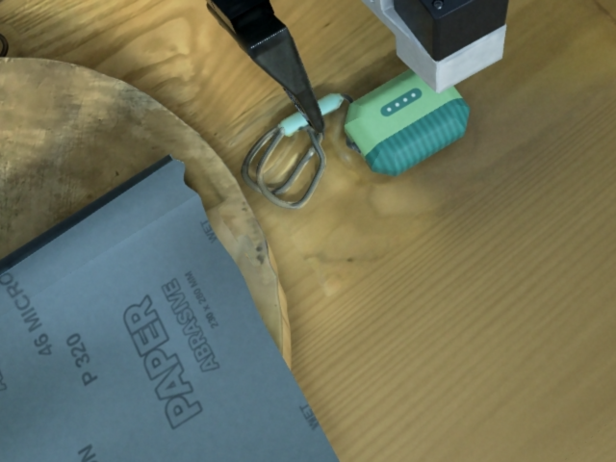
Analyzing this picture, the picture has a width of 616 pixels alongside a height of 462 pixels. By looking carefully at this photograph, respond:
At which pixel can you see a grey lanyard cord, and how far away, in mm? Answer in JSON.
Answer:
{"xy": [310, 153], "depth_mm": 441}

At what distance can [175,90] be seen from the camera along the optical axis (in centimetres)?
46.3

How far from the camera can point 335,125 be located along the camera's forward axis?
45.0 cm

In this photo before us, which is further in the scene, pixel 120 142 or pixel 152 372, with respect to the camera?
pixel 120 142

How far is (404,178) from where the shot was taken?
1.436 feet

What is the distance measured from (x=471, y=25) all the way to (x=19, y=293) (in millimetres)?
239

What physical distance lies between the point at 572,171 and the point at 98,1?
0.951 feet

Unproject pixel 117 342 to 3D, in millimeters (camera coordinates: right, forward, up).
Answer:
(-88, 374, -51)

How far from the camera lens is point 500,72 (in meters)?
0.452

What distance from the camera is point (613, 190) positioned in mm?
428

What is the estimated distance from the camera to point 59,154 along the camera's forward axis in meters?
0.407

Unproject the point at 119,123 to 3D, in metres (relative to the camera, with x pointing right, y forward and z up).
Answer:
(-0.095, 0.409, 0.054)

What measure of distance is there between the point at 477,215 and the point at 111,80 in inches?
7.99

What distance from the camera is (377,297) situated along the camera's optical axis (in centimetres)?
42.0

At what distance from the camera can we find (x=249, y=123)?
1.489 ft

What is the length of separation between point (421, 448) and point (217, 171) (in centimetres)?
16.7

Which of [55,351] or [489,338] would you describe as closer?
[55,351]

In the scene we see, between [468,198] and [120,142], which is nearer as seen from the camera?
[120,142]
